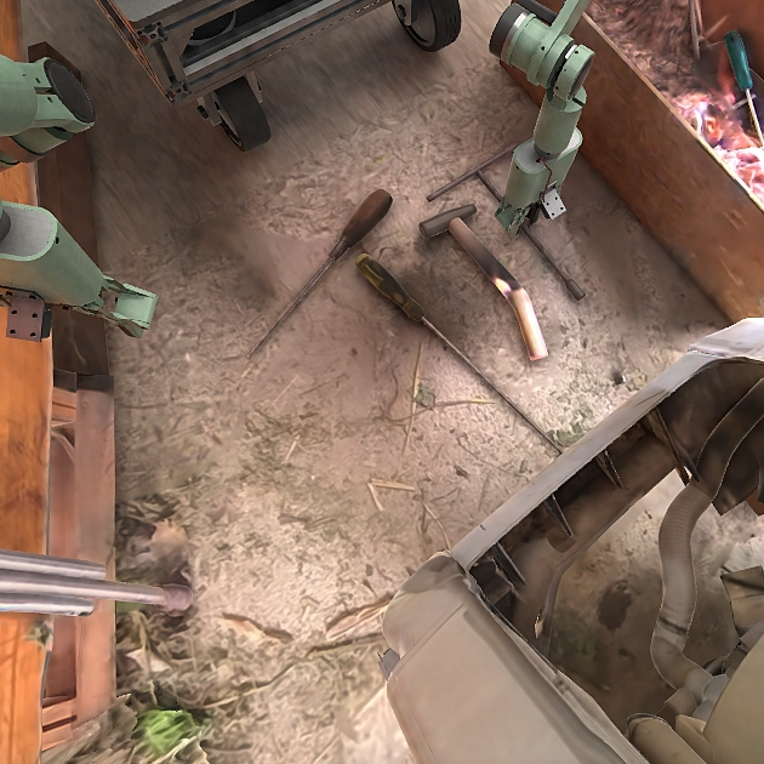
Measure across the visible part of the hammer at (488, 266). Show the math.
True size ~ 23.0 cm
Opposite edges: (441, 212), (539, 324)
Apparent size = sqrt((539 - 441)**2 + (324 - 212)**2) = 149 px
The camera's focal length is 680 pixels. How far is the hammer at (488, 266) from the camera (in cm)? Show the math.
Distance from the camera = focal length * true size / apparent size = 680 * 23.0 / 149 = 105.0 cm
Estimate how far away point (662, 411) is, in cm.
74.1
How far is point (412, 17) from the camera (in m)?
1.06
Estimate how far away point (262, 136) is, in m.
0.99
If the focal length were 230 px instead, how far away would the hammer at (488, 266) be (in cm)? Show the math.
Distance from the camera = focal length * true size / apparent size = 230 * 23.0 / 149 = 35.5 cm
